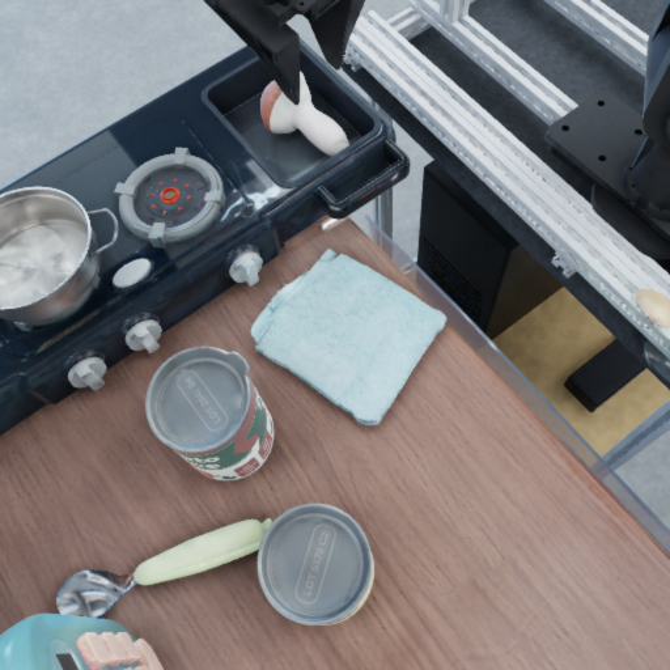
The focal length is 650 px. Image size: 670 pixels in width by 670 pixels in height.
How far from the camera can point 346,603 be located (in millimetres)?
371

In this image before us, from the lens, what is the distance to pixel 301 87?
1.738ft

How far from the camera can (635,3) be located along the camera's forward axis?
66.6 centimetres

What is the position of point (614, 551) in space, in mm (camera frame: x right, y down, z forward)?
(179, 138, 418)

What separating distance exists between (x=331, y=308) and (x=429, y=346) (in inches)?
3.12

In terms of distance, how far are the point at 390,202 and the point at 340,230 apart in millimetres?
379

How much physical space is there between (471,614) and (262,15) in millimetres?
398

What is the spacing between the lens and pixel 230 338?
503mm

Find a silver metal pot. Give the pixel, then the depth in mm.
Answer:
[64,251], 477 mm

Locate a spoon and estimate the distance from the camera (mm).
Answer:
(88, 589), 429 mm

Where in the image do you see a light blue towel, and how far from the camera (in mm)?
(347, 335), 487 mm

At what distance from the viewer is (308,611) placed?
0.371 meters

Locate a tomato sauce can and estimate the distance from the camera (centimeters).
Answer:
(198, 384), 40.6 centimeters

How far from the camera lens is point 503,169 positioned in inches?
21.69

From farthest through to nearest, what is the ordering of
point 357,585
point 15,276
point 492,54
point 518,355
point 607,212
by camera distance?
point 518,355 > point 492,54 > point 607,212 > point 15,276 > point 357,585

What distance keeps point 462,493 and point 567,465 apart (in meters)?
0.074

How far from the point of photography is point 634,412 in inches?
38.46

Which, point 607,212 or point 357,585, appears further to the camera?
point 607,212

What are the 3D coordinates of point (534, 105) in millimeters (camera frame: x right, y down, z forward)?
(179, -206, 586)

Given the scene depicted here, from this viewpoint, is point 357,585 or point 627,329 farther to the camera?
point 627,329

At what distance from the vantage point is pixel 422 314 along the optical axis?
1.603 ft
